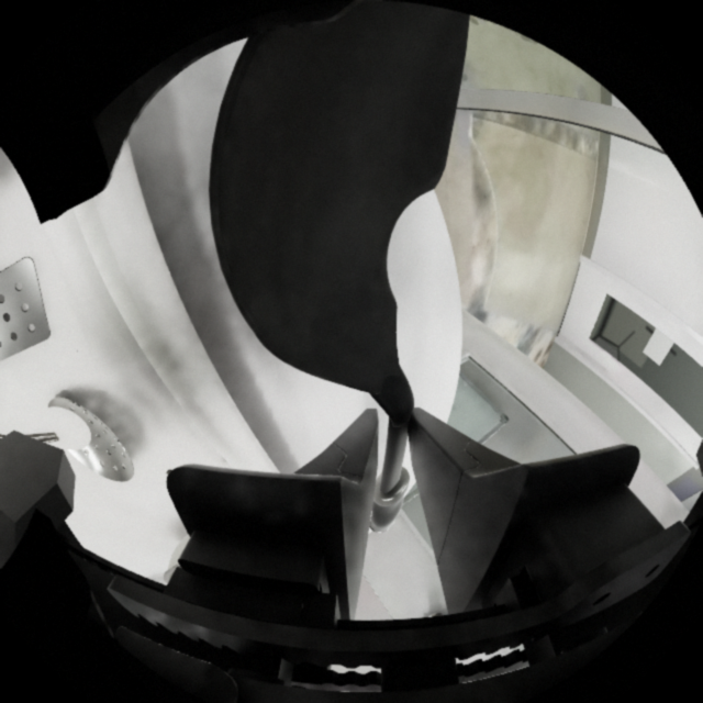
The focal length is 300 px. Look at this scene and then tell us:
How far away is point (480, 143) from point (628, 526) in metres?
1.31

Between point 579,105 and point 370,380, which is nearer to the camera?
point 370,380

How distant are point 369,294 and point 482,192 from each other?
130.2 cm

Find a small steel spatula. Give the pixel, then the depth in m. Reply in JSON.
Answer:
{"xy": [34, 316], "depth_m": 0.063}

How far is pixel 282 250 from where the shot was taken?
0.06 meters

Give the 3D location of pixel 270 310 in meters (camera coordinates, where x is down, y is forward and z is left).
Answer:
(-0.009, 0.063, 0.018)

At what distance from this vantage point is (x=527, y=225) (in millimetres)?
1357

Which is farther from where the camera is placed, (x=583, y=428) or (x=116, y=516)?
(x=583, y=428)

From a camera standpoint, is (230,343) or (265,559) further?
(230,343)

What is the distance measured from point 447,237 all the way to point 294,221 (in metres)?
0.11

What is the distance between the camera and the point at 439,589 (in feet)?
1.72

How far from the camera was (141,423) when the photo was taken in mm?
112

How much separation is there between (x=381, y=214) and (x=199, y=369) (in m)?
0.07

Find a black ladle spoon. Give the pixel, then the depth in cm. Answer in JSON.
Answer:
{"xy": [283, 138], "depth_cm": 4.5}

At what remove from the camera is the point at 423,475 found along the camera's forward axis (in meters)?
0.09

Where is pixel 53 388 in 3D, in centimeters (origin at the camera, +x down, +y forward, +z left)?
(1.5, 8.0, 12.2)

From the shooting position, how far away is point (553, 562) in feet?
0.09

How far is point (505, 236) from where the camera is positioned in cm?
131.3

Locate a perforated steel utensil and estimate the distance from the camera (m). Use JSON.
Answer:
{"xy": [93, 454], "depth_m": 0.104}

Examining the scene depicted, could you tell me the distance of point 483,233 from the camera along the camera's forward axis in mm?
1219
